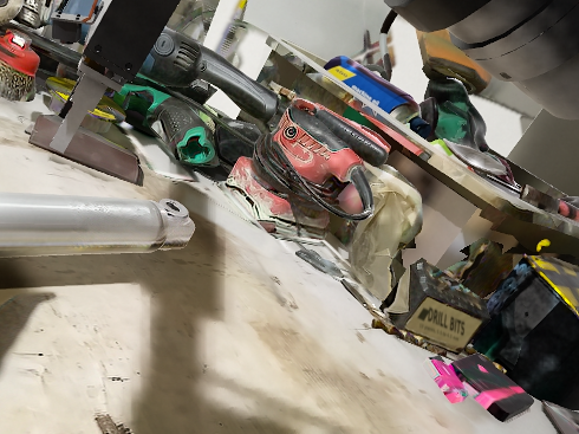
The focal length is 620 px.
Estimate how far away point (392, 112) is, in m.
0.74
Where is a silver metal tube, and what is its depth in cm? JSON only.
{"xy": [7, 225], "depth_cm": 33.3}
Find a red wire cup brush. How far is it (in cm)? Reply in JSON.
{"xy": [7, 62], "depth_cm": 61.0}
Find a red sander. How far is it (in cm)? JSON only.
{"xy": [287, 173], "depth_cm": 64.2}
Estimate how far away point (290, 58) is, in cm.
80.2
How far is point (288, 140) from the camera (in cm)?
65.9
